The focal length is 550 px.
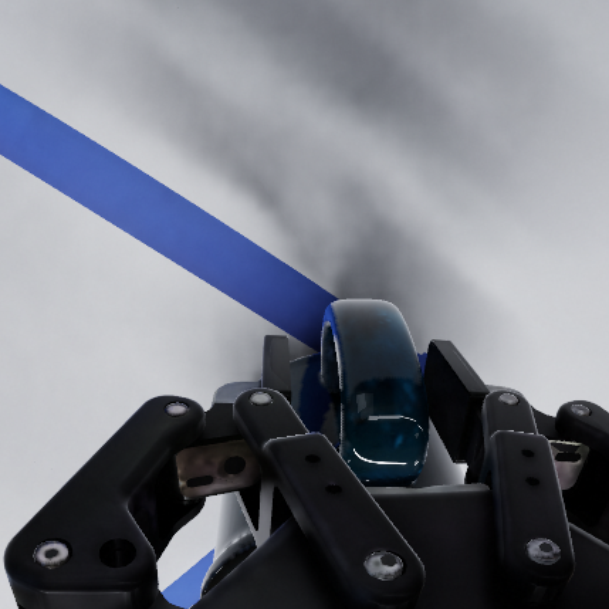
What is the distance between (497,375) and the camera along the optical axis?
23.5 cm

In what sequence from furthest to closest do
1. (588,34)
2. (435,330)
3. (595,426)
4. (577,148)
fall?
(435,330), (577,148), (588,34), (595,426)

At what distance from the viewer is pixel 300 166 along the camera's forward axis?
0.188 meters

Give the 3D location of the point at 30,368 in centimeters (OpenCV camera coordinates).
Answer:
(-12.1, 2.8, 22.1)

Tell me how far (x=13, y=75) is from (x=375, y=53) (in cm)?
12.7

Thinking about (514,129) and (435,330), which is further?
(435,330)

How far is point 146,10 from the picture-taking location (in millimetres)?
159

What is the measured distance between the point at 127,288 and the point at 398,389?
0.115m

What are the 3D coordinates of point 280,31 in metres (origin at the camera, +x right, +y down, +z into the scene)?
(-0.006, -0.090, 0.166)

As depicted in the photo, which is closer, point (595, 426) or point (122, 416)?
point (595, 426)

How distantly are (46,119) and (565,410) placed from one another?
0.614ft

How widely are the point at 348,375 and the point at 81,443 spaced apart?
0.157 m

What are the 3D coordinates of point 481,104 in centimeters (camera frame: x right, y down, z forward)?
(6.4, -7.1, 18.1)

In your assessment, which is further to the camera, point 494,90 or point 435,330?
point 435,330

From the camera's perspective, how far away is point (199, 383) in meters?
0.228

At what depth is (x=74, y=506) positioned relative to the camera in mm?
80

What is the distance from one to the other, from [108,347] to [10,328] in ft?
0.148

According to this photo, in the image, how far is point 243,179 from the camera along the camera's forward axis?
0.621ft

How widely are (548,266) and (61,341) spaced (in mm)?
206

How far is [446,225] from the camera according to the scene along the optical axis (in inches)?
7.93

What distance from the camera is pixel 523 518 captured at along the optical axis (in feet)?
0.261

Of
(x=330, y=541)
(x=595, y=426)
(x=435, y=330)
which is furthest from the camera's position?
(x=435, y=330)

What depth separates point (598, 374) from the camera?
239 millimetres
